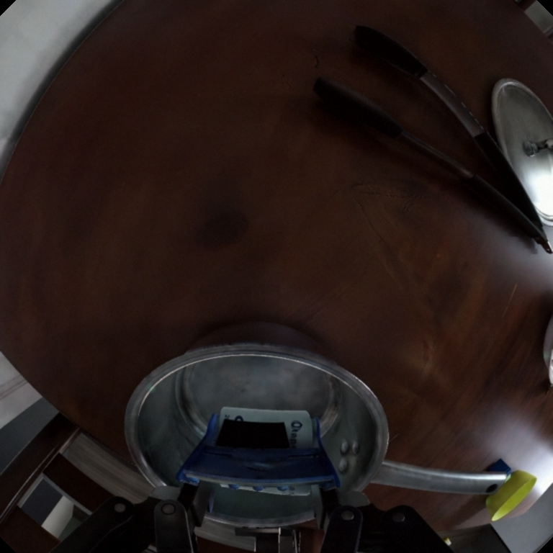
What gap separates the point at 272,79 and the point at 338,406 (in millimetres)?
272

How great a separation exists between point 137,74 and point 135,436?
28.4 centimetres

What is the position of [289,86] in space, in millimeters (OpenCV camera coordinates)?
(11, -152, 172)

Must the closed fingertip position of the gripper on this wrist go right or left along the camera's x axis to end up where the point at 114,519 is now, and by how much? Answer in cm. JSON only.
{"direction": "left", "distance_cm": 5.0}

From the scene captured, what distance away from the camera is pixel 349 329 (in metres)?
0.20

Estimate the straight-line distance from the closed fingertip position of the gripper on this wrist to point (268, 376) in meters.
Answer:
0.08

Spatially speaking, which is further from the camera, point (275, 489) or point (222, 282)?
point (222, 282)

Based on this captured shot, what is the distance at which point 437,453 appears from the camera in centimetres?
22.3

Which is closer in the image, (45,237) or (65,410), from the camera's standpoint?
(45,237)

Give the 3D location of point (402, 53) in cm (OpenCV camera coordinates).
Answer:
(10.9, -19.3, 14.9)

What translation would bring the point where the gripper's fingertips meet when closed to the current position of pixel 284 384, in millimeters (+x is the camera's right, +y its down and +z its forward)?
(13, -8, 83)

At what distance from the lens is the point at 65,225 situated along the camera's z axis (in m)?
0.18

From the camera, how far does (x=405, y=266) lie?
0.19m

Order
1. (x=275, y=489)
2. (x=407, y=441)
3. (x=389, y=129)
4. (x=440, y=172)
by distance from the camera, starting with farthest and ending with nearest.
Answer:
1. (x=407, y=441)
2. (x=440, y=172)
3. (x=389, y=129)
4. (x=275, y=489)

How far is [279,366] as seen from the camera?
0.19 metres

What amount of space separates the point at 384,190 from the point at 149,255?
18.9 centimetres

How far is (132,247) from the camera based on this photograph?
18.4 centimetres

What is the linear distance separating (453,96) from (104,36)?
0.36 metres

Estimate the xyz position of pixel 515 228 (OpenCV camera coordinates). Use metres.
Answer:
(0.252, -0.051, 0.192)

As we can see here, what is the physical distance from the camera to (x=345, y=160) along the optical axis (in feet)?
0.59

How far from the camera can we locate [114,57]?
0.16m

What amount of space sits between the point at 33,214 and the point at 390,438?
0.42 meters

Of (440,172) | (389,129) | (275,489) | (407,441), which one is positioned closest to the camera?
(275,489)

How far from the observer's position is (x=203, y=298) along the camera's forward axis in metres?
0.19

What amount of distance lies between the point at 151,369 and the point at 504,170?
1.235 feet

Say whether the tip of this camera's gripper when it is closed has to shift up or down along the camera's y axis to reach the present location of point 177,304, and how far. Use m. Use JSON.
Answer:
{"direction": "up", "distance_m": 0.072}
